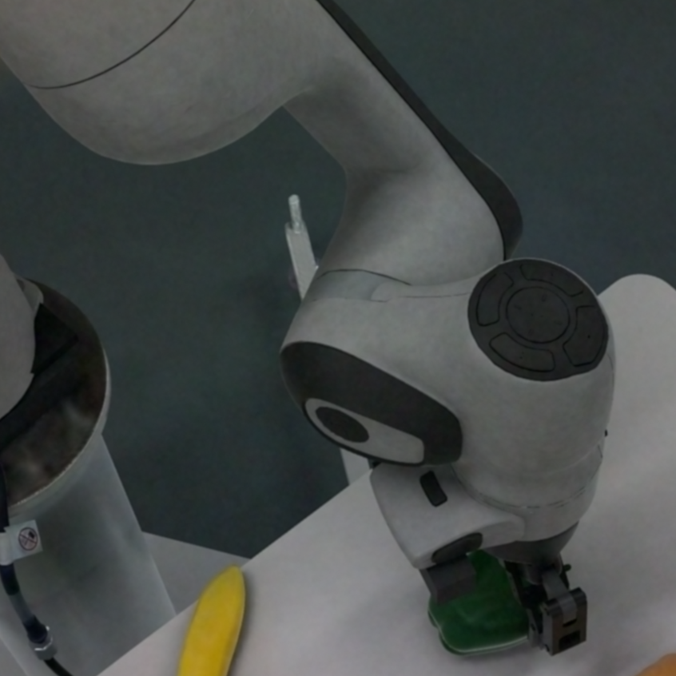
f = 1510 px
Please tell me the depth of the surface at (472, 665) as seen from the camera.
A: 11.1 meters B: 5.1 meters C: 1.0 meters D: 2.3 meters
C
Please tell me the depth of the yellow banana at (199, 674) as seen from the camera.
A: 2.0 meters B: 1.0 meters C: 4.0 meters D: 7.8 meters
B
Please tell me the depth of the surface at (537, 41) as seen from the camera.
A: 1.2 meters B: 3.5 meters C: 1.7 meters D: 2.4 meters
D
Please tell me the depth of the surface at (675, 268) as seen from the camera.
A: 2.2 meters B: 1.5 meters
A
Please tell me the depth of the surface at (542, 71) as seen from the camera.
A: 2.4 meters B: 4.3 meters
A
